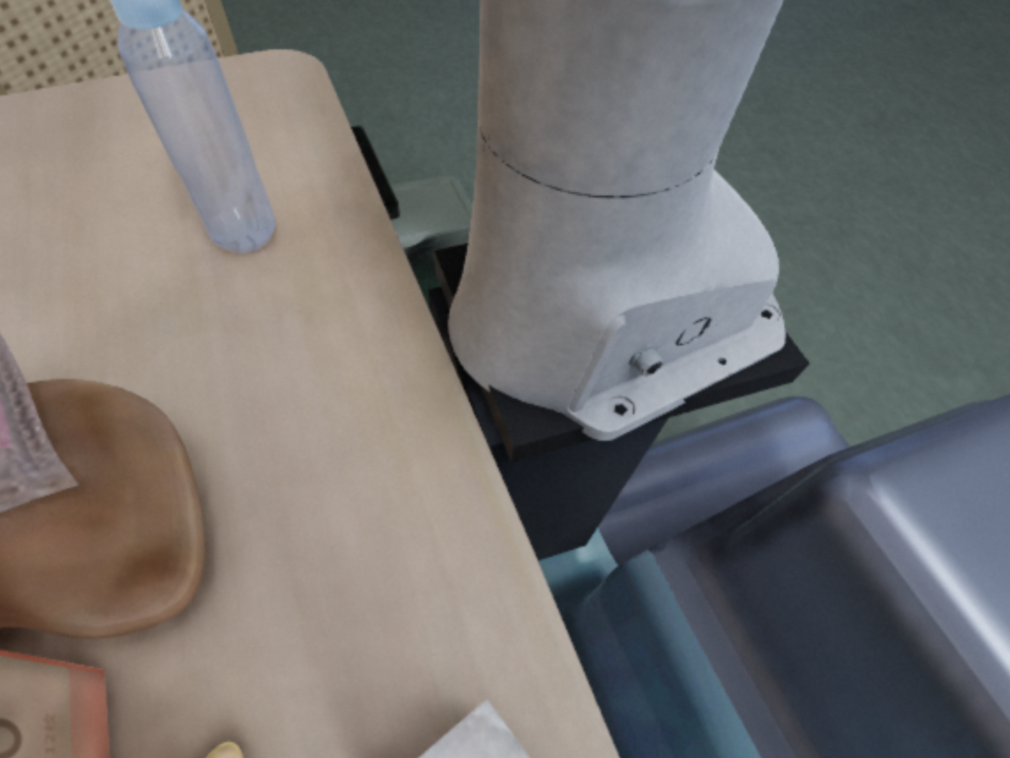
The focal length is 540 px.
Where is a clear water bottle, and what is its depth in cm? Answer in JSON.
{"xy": [242, 222], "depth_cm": 39.2}
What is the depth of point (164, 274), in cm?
41.1
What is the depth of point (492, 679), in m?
0.279
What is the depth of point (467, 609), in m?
0.296
